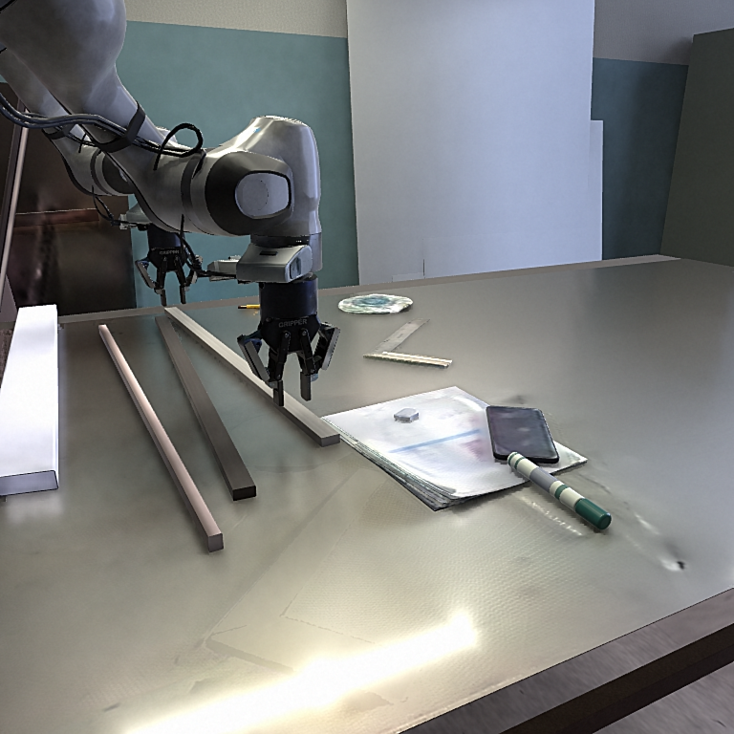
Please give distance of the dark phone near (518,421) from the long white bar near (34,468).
0.598 m.
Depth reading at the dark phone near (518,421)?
0.865 m.
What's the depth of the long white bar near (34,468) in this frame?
0.712 m.
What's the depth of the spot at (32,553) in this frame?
0.605 m.
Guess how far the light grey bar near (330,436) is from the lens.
0.820 m.
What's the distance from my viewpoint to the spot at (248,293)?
2.525 m.
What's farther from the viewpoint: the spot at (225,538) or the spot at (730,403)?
The spot at (730,403).
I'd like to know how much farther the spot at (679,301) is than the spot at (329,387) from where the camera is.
0.572 m.
